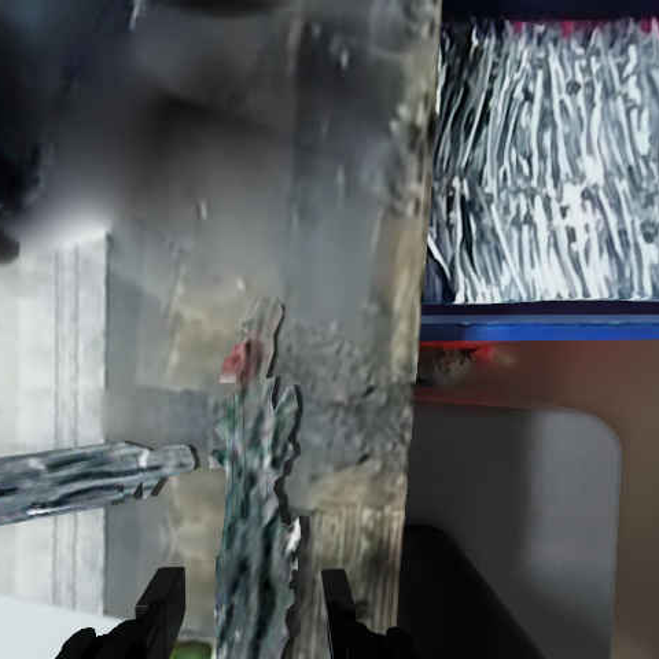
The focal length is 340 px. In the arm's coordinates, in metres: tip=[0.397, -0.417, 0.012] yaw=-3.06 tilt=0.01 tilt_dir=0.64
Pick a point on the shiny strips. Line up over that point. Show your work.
Shiny strips: pixel (466, 183)
Where the gripper would land: (257, 562)
Error right in the image ≈ 0.142 m
Error up in the image ≈ 0.198 m
Image right, in the arm's axes = (cos(yaw), sin(yaw)) = (cos(-3.06), sin(-3.06)) = (-0.997, -0.082)
Image up, in the arm's axes = (-sin(yaw), cos(yaw)) = (0.082, -0.997)
Move = error right × image right + error up × image up = 0.142 × (-0.997, -0.082) + 0.198 × (0.082, -0.997) = (-0.125, -0.209) m
New position = tip + move = (0.397, -0.417) + (-0.125, -0.209) = (0.272, -0.626) m
Distance to move = √((-0.125)² + (-0.209)²) = 0.244 m
Lined up before moving (within 0.02 m)? 0.244 ≥ 0.02, so no
